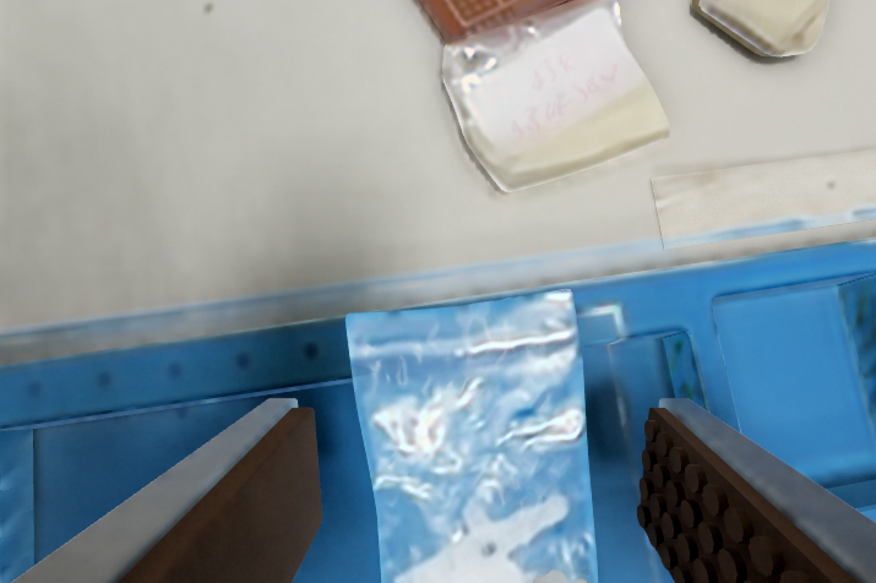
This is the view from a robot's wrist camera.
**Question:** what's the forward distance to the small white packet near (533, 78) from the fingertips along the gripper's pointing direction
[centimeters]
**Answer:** 3.3 cm

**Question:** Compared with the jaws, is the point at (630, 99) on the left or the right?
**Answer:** Right

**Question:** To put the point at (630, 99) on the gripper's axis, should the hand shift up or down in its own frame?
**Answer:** Up

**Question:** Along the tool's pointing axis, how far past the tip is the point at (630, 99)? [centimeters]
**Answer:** 3.5 cm

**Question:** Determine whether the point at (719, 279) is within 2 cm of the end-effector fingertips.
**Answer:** No

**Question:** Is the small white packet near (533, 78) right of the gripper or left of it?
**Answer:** Right

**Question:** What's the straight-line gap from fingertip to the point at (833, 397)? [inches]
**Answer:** 2.9 in

